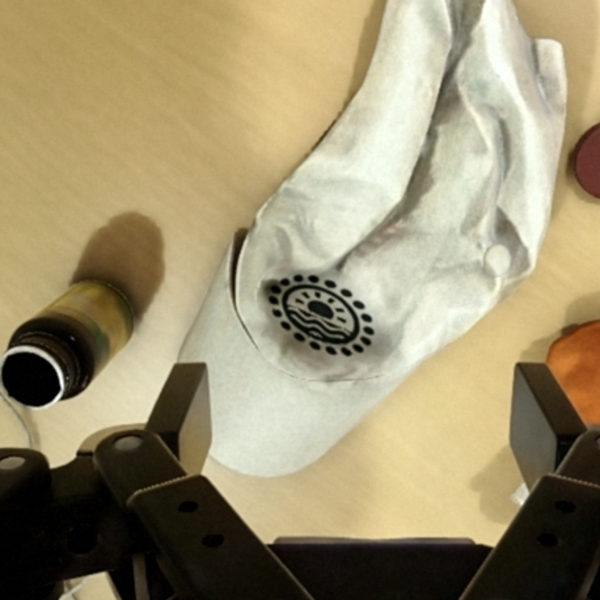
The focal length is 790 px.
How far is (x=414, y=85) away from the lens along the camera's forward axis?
35.9 centimetres

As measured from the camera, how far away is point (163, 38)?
1.365 feet

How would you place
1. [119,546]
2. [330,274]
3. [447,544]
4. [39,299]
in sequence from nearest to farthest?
[447,544] → [119,546] → [330,274] → [39,299]

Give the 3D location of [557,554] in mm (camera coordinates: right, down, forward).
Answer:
(33, 32, 99)

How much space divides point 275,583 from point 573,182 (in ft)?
1.179

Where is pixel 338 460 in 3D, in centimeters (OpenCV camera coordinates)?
(2.4, 9.9, 48.7)

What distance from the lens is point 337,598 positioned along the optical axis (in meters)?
0.103

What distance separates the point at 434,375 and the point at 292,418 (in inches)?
3.72

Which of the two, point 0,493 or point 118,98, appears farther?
point 118,98

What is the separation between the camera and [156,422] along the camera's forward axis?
151mm

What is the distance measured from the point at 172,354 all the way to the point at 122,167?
0.377 feet

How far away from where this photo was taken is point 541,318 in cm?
43.7

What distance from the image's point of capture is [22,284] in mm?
477

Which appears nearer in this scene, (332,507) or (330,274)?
(330,274)

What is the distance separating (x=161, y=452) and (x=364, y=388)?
0.279 metres

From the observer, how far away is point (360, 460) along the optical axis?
1.590 ft

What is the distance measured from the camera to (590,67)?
0.389m
